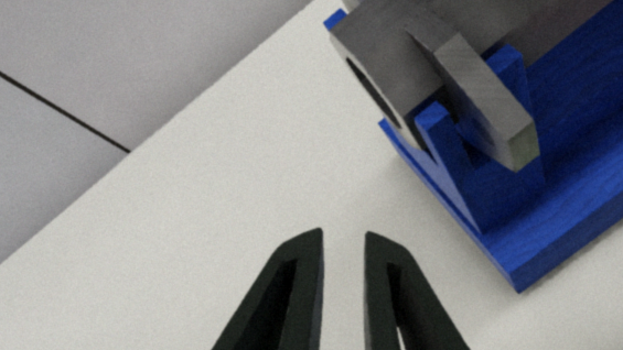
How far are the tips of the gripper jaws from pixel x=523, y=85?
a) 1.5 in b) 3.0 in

b

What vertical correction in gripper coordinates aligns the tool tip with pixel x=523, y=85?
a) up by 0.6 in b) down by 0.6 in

a

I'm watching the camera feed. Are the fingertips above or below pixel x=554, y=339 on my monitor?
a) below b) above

b

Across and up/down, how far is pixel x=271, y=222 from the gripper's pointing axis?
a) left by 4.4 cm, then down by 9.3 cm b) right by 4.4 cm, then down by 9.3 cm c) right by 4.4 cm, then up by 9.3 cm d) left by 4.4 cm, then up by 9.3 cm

a

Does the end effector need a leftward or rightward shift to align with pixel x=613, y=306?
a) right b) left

a

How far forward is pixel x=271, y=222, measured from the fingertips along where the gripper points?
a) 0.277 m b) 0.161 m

b

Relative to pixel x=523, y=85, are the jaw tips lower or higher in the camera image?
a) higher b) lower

b

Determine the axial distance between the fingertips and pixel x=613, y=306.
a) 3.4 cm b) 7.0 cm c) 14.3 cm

b

